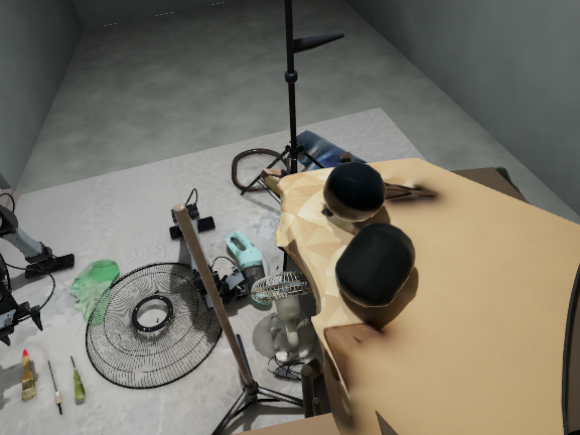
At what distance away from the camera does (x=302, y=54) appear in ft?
9.48

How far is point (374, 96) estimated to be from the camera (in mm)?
2511

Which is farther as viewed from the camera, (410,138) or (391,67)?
(391,67)

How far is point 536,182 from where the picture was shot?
196.9 cm

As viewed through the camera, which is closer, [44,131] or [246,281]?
[246,281]

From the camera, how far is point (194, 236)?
2.336 ft

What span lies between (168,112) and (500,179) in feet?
6.14

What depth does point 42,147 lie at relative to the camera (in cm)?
232.2

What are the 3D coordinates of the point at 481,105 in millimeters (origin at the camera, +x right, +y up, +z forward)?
(990, 579, 2225)

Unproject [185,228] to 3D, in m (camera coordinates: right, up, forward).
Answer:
(-0.175, -0.018, 0.687)

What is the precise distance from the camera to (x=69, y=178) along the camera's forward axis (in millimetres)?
2130

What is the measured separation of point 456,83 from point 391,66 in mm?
498

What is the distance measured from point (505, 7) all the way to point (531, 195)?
0.84 meters

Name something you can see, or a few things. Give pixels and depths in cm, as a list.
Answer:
- tripod stand (246, 372): 115.7 cm
- black fan cage (134, 322): 148.9 cm
- small desk fan (293, 337): 136.3 cm

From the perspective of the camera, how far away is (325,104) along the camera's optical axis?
97.57 inches

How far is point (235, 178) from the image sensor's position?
203.3cm

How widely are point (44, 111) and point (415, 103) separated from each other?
221.8 centimetres

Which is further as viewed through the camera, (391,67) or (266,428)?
(391,67)
